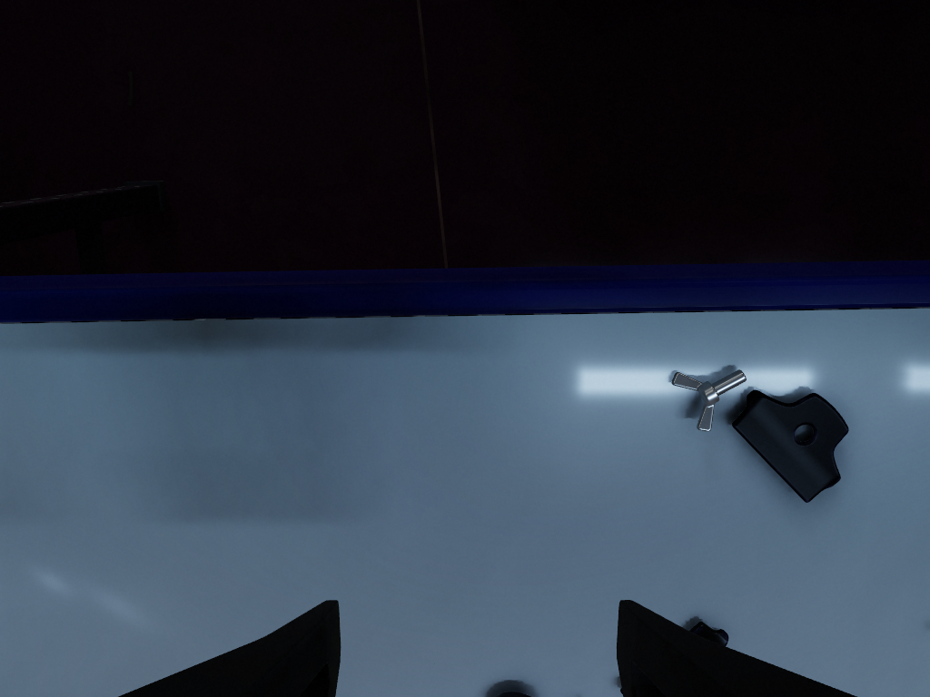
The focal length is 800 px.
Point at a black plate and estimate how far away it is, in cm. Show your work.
Pixel: (829, 427)
Edges: (767, 463), (830, 403)
Apparent span = √((830 - 767)² + (463 - 403)²) = 87 px
Physical span ≈ 3.1 cm
Distance = focal length · physical span / apparent span = 800 · 3.1 / 87 = 28.5 cm
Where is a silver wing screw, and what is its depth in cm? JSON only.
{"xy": [706, 424], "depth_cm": 29.0}
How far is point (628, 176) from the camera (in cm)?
103.4
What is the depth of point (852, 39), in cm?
99.2
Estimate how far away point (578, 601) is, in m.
0.32
